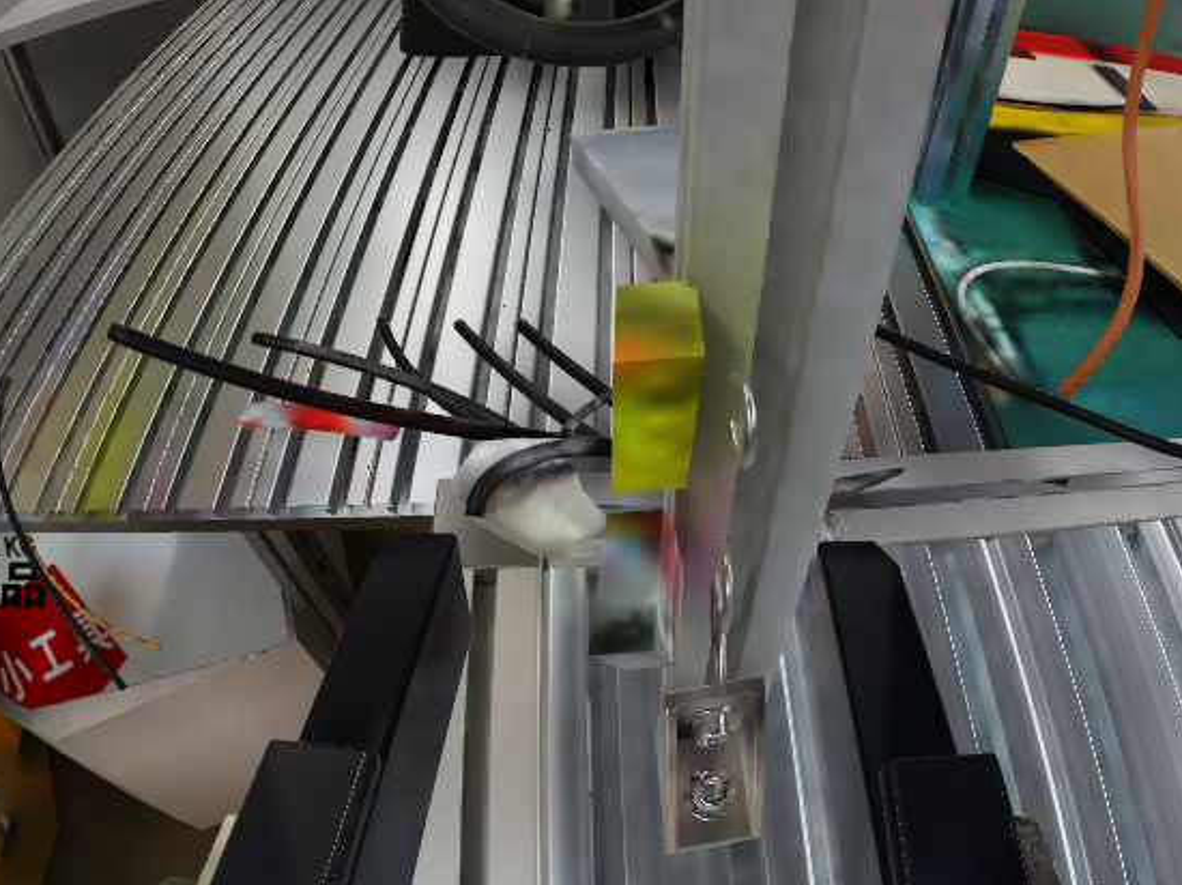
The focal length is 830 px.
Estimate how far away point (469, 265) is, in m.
0.45
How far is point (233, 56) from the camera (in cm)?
70.1
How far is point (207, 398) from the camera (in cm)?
39.0
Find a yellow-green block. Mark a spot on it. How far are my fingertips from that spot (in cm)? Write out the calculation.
Where the fingertips would meet: pixel (633, 589), depth ≈ 10.3 cm
Yellow-green block: pixel (647, 385), depth ≈ 10.7 cm
Ahead = object depth - fingertip depth = 10.7 - 10.3 = 0.4 cm
Right of the fingertips ≈ 0.2 cm
Down from the fingertips ≈ -2.6 cm
Total distance = √(ahead² + right² + down²) = √(0.4² + 0.2² + (-2.6)²) = 2.6 cm
